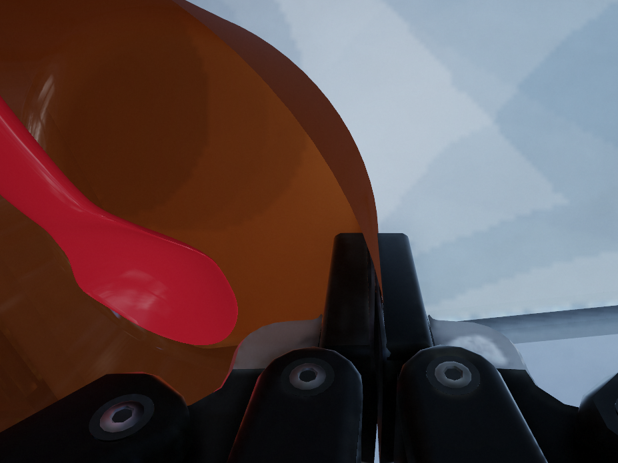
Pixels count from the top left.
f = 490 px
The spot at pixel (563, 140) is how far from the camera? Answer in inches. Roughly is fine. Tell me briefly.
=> Looks like 4 inches.
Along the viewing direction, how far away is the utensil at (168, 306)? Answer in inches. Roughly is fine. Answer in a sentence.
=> The depth is 6 inches.
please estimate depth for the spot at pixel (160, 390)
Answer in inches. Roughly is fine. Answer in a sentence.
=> It's about 2 inches away.
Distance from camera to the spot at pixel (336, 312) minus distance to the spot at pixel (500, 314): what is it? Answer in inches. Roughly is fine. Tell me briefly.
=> Around -3 inches, I think.
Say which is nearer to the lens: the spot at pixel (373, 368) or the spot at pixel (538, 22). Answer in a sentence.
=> I'd say the spot at pixel (373, 368).
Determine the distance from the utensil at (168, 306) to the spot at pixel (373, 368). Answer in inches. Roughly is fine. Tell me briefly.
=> roughly 4 inches
